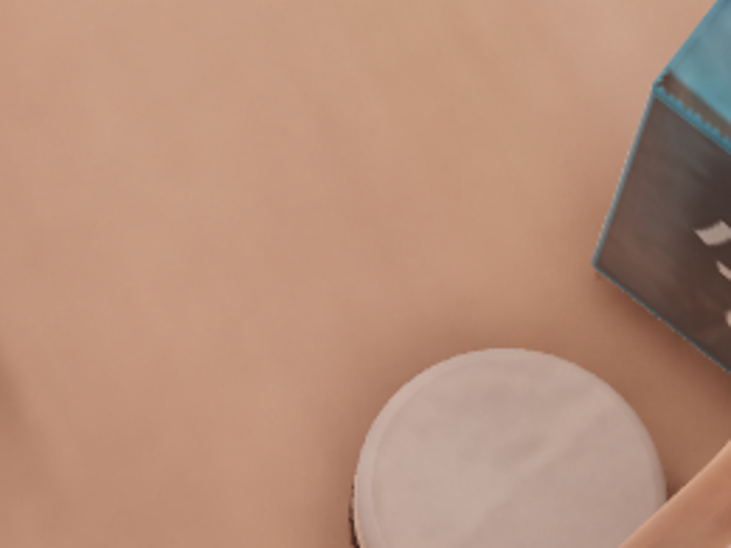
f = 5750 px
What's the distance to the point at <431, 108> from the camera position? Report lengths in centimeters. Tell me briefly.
80.6cm, roughly.
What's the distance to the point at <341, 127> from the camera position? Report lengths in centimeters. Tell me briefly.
80.3cm, roughly.
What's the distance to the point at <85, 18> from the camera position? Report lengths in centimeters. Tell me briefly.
80.6cm, roughly.
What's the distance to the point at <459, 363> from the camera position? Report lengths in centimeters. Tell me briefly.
77.1cm, roughly.
